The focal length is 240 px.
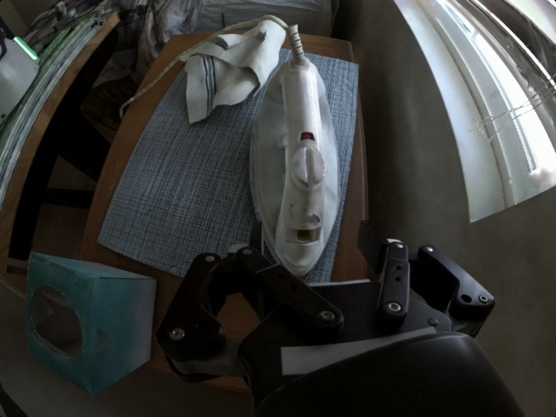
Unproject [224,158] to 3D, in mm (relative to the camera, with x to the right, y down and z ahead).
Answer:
(-74, -69, 324)

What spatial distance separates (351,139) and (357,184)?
0.235 feet

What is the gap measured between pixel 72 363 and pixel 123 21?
0.95 m

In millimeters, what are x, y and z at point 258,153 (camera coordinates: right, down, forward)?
(-23, -67, 283)

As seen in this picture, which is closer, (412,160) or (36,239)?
(412,160)

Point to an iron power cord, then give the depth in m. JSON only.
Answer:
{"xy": [236, 26], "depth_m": 0.204}

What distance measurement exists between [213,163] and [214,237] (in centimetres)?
10.4

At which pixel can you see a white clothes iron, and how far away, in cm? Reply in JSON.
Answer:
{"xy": [296, 94], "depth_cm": 20.3}

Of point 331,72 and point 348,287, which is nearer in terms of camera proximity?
point 348,287

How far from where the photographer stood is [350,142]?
0.33 m

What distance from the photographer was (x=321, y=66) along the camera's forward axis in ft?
1.27

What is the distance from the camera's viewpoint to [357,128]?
1.137ft

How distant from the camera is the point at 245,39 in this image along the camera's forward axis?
325 mm

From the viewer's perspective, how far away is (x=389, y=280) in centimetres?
8.7

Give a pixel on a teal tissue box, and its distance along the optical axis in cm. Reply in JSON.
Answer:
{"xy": [92, 323], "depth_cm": 14.1}

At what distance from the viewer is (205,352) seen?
6.7cm

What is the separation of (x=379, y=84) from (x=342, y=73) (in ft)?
0.49

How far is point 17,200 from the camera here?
22.4cm

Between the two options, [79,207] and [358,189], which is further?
[79,207]

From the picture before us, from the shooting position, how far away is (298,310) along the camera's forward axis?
7.5 centimetres
